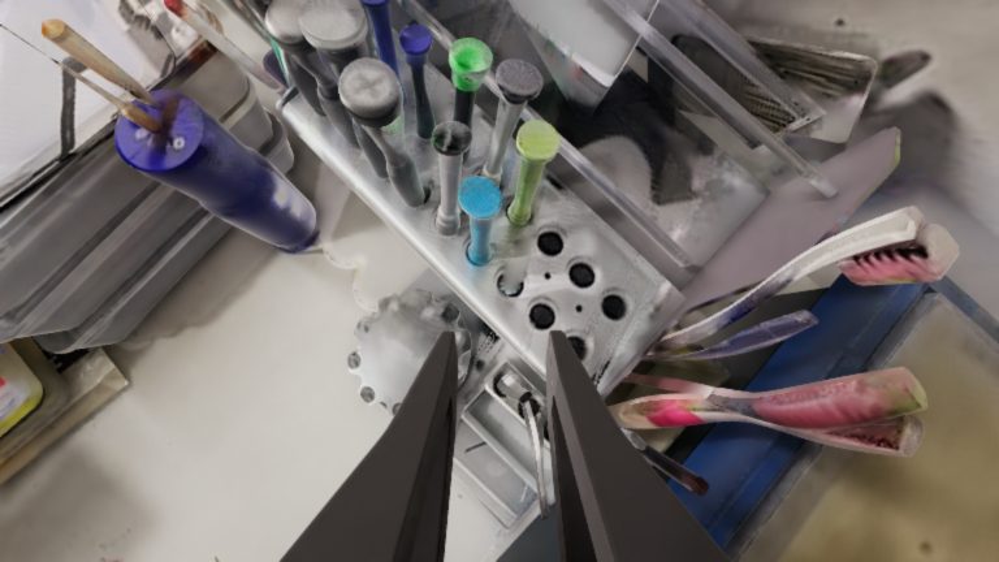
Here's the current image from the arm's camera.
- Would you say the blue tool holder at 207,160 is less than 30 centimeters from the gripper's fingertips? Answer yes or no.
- Yes
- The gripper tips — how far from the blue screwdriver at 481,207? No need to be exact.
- 4 centimeters
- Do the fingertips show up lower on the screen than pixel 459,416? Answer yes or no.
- No
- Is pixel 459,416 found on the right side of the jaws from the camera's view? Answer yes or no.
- No
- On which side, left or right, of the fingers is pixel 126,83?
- Left
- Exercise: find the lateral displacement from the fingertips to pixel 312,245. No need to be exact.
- Left 13 centimeters
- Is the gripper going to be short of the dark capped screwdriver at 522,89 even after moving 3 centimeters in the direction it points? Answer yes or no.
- Yes
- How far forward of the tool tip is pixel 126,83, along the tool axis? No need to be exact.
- 10 centimeters
